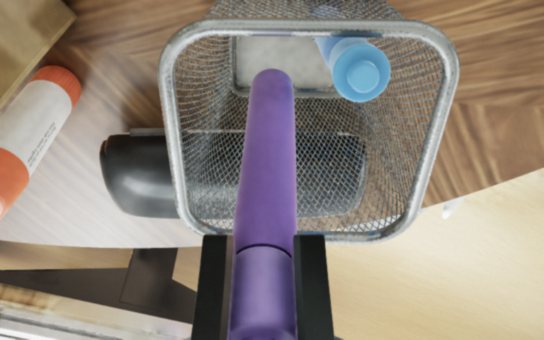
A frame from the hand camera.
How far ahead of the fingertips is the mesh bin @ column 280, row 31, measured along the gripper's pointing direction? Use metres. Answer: Ignoring sideways offset, the mesh bin @ column 280, row 31 is ahead of the fingertips along the gripper's axis by 0.071 m.
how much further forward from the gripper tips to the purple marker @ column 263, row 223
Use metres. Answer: Along where the gripper points, the separation between its tips and the purple marker @ column 263, row 223 is 0.008 m.
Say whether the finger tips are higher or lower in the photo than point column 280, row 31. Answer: The finger tips are lower in the photo.
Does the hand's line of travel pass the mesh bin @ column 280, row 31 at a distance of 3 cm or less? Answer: yes
